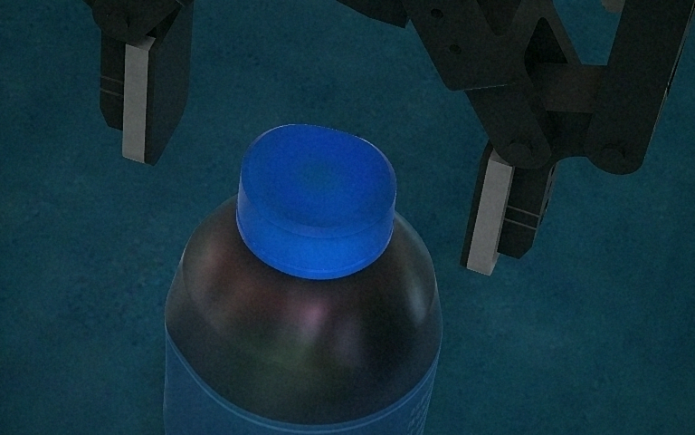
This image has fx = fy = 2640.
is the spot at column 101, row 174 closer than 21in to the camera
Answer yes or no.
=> no
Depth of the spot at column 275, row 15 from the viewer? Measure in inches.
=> 31.7
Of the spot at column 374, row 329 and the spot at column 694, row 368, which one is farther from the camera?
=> spot at column 694, row 368
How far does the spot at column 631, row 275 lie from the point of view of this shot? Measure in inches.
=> 29.5
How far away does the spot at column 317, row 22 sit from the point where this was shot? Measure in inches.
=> 31.7
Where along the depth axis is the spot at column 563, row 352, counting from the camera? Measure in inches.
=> 28.7
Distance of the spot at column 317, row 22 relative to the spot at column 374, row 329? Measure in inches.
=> 9.6
